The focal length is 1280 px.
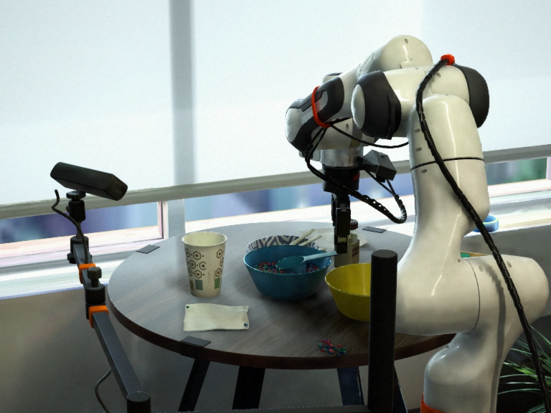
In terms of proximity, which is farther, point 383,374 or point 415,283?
point 415,283

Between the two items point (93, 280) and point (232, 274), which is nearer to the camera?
point (93, 280)

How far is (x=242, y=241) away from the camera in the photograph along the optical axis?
2863mm

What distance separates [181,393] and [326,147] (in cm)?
120.8

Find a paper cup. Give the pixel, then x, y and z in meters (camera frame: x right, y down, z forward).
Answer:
[197,256], at (-0.152, 0.097, 2.504)

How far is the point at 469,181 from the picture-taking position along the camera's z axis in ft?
6.131

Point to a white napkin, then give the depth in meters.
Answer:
(227, 316), 2.426 meters

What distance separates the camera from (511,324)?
1.863 metres

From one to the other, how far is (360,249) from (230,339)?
564 mm

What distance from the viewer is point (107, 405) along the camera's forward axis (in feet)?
10.827

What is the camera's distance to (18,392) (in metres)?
3.201

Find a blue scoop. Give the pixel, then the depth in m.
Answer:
[291,264], 2.606 m

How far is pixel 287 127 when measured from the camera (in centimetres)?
237.6

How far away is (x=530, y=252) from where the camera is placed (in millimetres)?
3645

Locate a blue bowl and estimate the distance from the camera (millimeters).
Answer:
(286,286), 2497 millimeters

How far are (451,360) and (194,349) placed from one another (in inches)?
23.10

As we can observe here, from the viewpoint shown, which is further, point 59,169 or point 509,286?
point 59,169

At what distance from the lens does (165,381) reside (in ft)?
10.961

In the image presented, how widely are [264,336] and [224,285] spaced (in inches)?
10.89

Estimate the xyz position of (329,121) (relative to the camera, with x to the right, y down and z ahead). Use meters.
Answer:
(0.096, -0.150, 2.269)

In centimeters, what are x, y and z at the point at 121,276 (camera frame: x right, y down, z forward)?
(-31.8, 14.5, 265.2)
